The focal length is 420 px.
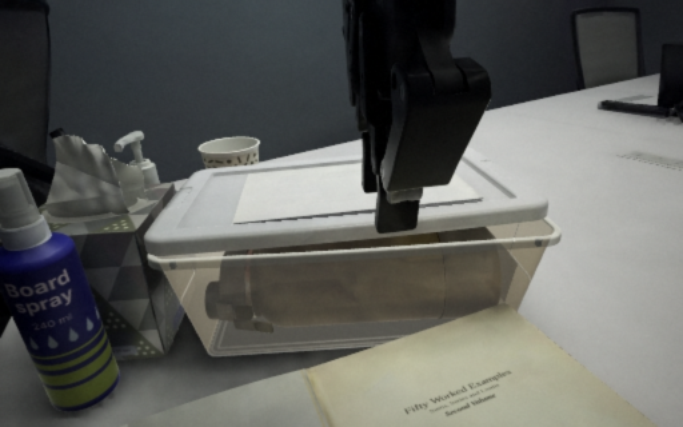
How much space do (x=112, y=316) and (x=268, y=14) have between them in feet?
5.641

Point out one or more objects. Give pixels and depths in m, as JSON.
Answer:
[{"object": "white paper", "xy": [295, 202], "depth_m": 0.385}, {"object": "white tissue", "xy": [114, 190], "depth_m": 0.357}, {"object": "blue spray bottle", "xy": [47, 326], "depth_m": 0.301}, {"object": "white container lid", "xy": [508, 199], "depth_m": 0.354}]

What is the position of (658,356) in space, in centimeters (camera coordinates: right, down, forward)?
(27.2, 12.3, 36.3)

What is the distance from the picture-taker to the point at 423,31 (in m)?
0.141

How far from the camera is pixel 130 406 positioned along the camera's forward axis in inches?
13.40

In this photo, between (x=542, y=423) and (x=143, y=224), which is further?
(x=143, y=224)

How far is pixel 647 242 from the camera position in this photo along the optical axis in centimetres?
53.8

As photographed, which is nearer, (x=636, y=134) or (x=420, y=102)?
(x=420, y=102)

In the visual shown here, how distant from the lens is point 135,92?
64.33 inches

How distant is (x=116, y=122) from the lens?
163.3cm

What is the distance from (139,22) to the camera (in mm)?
1564

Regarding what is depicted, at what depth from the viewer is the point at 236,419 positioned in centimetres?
27.2

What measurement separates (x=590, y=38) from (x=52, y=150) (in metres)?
2.091

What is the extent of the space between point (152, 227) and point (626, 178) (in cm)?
76.5

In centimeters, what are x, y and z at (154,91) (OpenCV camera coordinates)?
(-73.9, -48.1, 166.7)

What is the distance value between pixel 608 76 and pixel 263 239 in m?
1.923

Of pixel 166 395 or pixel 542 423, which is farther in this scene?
pixel 166 395

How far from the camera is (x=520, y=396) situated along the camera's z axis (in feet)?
0.921
